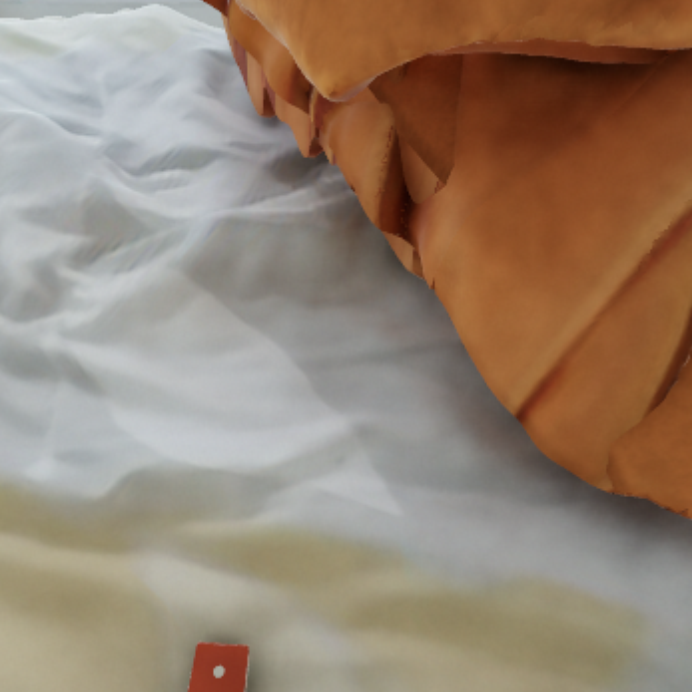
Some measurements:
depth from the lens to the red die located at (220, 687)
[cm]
10.2 centimeters

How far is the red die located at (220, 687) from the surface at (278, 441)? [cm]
8.7 centimeters

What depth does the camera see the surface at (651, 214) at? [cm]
13.7 centimeters

